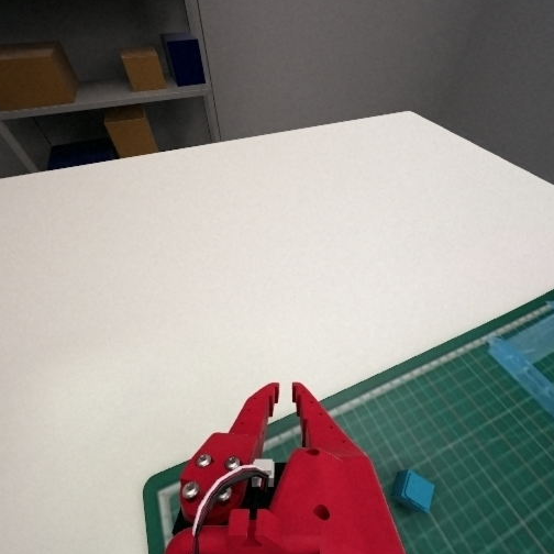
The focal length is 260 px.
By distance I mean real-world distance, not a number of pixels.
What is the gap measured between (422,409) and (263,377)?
12.8 centimetres

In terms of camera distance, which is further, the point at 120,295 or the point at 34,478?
the point at 120,295

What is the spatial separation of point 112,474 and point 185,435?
5.0 centimetres

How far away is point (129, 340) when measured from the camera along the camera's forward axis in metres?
0.24

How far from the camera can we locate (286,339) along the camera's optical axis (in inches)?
9.53

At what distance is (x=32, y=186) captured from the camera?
42.5cm

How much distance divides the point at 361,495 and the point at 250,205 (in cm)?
35.6

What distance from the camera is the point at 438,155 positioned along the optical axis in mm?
480

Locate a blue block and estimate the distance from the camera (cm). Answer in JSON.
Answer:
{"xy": [405, 482], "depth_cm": 15.1}

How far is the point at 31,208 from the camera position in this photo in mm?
386

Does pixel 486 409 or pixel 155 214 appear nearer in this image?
pixel 486 409

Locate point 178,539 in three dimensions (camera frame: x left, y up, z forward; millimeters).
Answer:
(25, -68, 64)

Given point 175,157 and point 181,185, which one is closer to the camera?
point 181,185

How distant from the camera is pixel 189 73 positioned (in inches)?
57.86

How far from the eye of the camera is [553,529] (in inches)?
5.85

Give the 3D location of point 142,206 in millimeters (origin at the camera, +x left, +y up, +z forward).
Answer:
(189, 98, 387)

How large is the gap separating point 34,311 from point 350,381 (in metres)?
0.31

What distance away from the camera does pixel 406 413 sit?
19.4 cm
